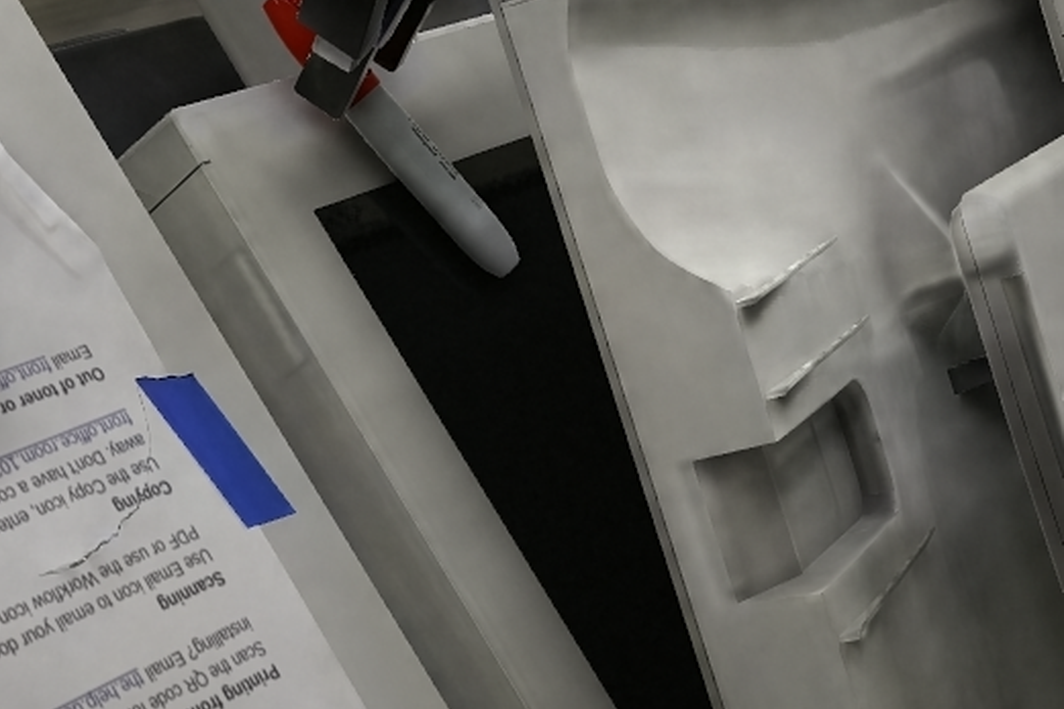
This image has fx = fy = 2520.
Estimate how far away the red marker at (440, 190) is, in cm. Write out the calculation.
Real span ≈ 8.6 cm
Edges: (362, 98), (510, 271)
Apparent span = √((510 − 362)² + (271 − 98)²) = 228 px
Depth = focal length × real span / apparent span = 2520 × 8.6 / 228 = 95.1 cm
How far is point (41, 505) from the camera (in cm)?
79.8
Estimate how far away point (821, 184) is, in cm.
90.8
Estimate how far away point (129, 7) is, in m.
2.480
